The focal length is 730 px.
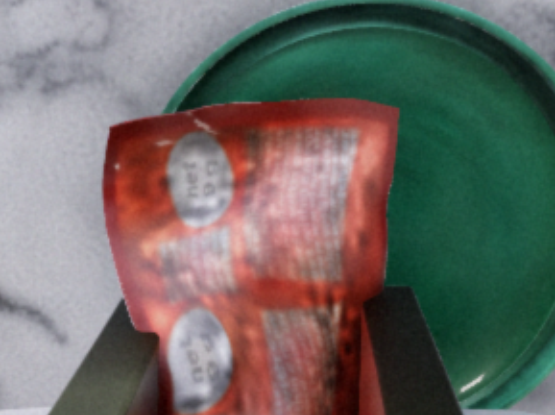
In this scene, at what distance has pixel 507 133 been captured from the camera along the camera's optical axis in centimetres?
12.8

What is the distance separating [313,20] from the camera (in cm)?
12.5

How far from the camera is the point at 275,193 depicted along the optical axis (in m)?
0.09

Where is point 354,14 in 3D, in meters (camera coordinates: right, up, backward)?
(0.013, 0.034, -0.124)

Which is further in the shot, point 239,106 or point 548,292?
point 548,292

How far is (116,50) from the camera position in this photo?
0.13m

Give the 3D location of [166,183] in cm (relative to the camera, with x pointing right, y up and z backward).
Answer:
(-1.3, 0.3, -8.6)

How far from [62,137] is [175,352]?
0.07 m

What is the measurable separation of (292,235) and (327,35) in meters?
0.05

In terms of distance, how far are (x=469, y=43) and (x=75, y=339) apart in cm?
9.5

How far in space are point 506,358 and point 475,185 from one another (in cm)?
3.5

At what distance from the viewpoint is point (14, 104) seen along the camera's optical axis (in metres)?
0.13

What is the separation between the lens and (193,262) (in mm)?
85

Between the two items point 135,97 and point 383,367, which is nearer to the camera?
point 383,367

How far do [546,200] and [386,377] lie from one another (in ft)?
0.24

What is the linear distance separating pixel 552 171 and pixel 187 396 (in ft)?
0.27

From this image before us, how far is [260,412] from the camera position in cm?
8.5

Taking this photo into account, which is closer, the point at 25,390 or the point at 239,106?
the point at 239,106

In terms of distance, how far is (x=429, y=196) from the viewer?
0.429ft

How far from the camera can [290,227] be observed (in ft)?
0.28

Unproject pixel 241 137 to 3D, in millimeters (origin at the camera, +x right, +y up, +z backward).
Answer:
(-4, 8, -87)
